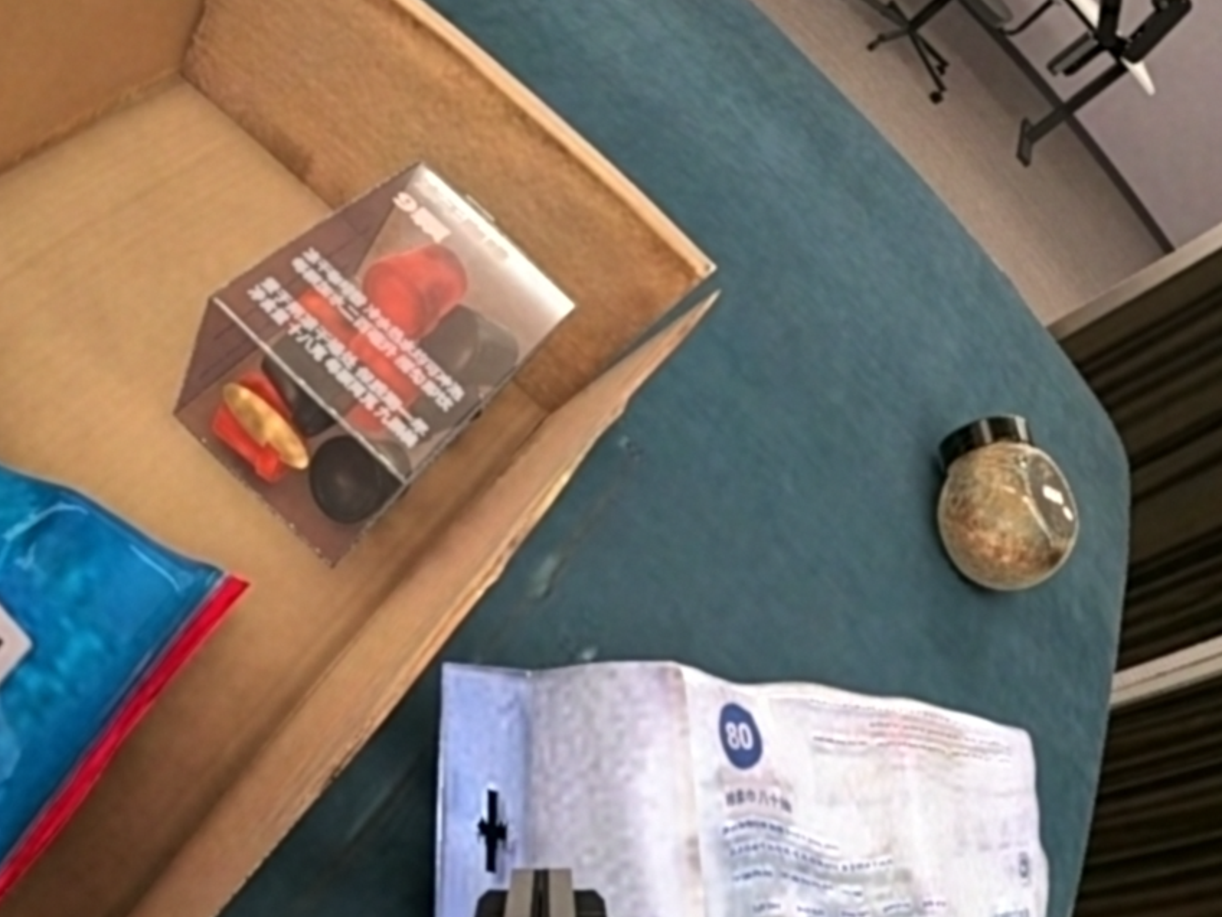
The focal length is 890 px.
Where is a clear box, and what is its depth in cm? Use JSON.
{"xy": [304, 407], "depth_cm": 25.9}
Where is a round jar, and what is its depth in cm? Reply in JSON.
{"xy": [983, 511], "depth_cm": 49.1}
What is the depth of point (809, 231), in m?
0.60
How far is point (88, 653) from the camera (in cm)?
21.3
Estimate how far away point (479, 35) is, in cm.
49.8
